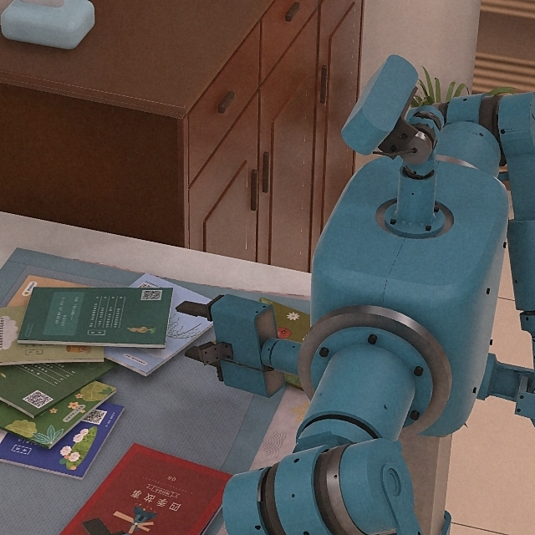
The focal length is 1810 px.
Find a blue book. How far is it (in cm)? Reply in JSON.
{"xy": [91, 435], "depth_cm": 266.2}
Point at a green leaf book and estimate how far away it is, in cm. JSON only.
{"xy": [49, 428], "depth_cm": 265.7}
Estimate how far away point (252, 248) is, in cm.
359.9
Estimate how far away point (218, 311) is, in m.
2.657
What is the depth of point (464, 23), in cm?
439.0
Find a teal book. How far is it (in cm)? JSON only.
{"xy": [51, 316], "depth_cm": 286.3}
